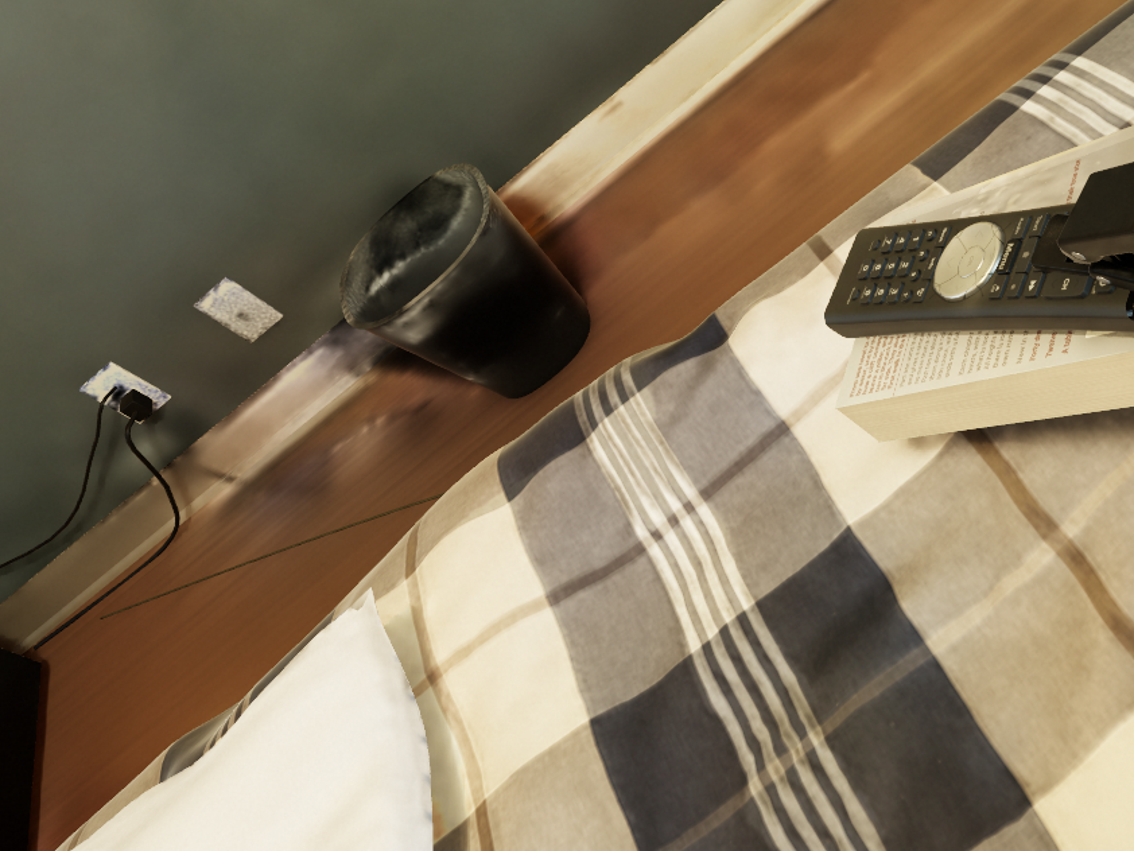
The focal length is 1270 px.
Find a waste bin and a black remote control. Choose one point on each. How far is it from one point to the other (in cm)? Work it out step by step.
Waste bin: at (449, 276), depth ≈ 160.8 cm
Black remote control: at (894, 292), depth ≈ 53.2 cm
Difference across the image ≈ 37.1 cm
Depth difference = 160.8 − 53.2 = 107.6 cm
Total distance = √(difference across the image² + depth difference²) = √(37.1² + 107.6²) = 113.8 cm
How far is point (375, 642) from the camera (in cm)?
66.0
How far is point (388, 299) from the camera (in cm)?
179.1
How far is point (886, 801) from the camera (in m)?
0.53
